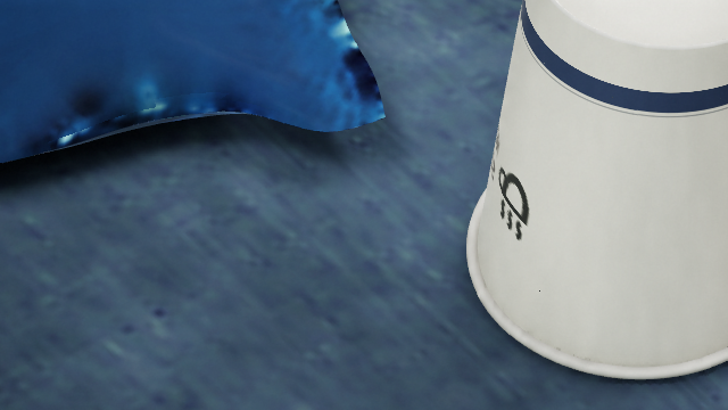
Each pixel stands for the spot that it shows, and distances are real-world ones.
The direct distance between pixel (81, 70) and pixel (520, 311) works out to 12 centimeters.
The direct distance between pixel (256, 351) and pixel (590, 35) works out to 11 centimeters.
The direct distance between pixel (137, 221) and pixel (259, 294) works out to 4 centimeters.
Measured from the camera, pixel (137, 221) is 58 centimeters away.
